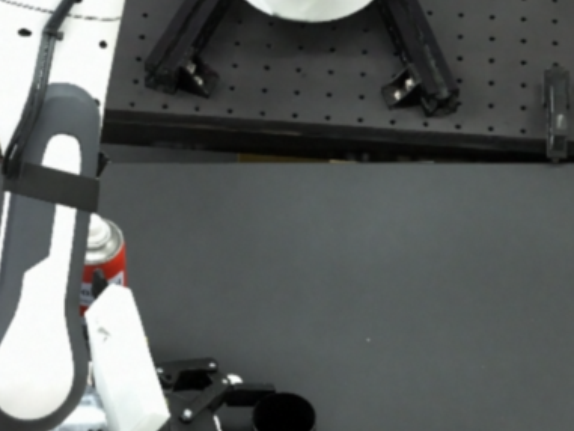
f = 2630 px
Report the depth value at the point at (558,214). Use metres. A rough figure will do. Digits only.
2.3
Compute the depth of the point at (476,272) in camera coordinates. Use metres. A rough figure will do. Digits only.
2.3
Compute the depth of the point at (472,65) in camera coordinates. Use metres. A rough figure will do. Digits only.
2.5
What's the length of the vector from the point at (270,112) to the point at (476,272) in metres? A rough figure will do. Digits only.
0.3
How far is the point at (234,229) from where the picture was taken in metres? A rough figure will do. Digits only.
2.3
Quick one: the point at (11,112) or the point at (270,112), which is farther out from the camera?
point at (270,112)
Tell me how far into the scene the point at (481,275) sits, measured from the camera. Use metres. A rough figure will do. Digits only.
2.3
Tell me how far it is between the point at (558,214) and the point at (472,65). Use metres. A rough figure will do. Digits only.
0.2
